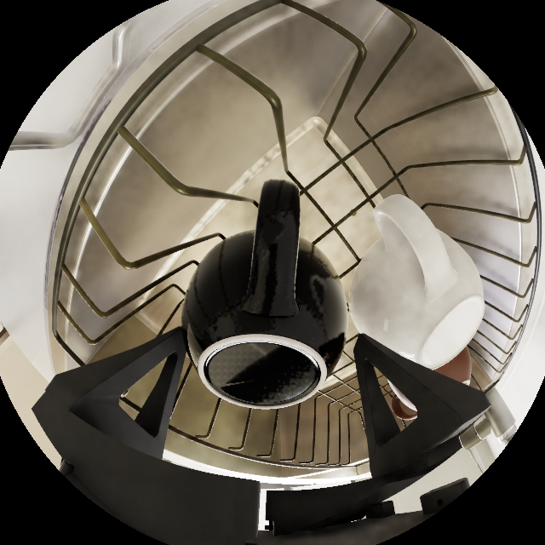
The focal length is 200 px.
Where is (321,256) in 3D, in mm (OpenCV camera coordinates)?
(27, -9, 107)

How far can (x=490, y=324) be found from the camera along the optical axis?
0.099 m

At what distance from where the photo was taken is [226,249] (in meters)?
0.099

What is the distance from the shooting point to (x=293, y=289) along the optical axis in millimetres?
71

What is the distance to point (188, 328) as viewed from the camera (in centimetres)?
8.4

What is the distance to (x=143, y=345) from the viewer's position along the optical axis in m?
0.071

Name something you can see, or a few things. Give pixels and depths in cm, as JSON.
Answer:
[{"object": "dark wire sink rack", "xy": [101, 146], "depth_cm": 3.1}, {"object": "white mug", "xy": [398, 287], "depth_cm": 9.0}, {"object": "black mug", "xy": [238, 336], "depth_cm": 6.9}]

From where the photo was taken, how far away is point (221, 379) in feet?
0.272

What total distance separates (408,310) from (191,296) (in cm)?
10.7

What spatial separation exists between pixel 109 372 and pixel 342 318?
0.099 m

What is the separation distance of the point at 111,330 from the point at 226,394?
0.219 ft

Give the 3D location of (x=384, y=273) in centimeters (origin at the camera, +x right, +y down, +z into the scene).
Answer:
(6.3, 0.1, 10.1)

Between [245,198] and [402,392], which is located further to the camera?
[245,198]

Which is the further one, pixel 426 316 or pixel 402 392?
pixel 426 316

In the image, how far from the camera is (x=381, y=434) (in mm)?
64

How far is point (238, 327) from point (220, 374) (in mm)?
30

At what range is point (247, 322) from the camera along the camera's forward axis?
2.80 inches

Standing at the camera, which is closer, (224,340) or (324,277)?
(224,340)
